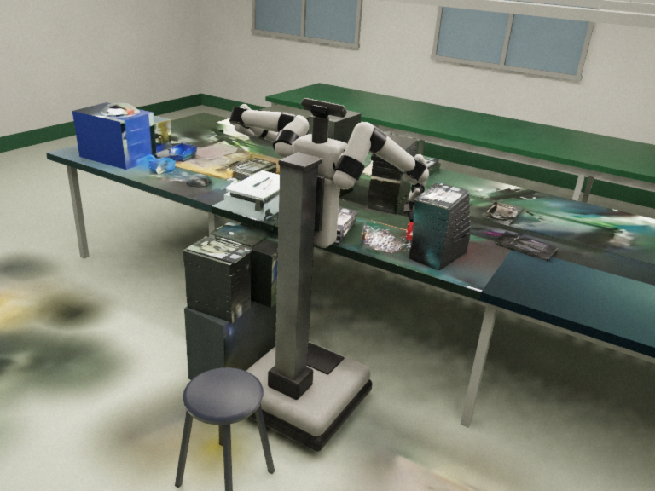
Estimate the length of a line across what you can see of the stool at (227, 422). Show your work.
Physical span ≈ 41.6 cm
Endpoints: (224, 484), (230, 367)
Span in pixels = √((230 − 224)² + (484 − 367)²) = 117 px
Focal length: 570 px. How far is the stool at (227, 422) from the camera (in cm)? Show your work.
Depth = focal length × physical span / span in pixels = 570 × 41.6 / 117 = 202.7 cm
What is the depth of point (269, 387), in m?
2.486
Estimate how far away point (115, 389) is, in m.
2.708
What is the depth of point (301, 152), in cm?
213.8
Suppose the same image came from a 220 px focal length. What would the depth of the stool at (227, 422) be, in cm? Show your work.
Depth = focal length × physical span / span in pixels = 220 × 41.6 / 117 = 78.2 cm
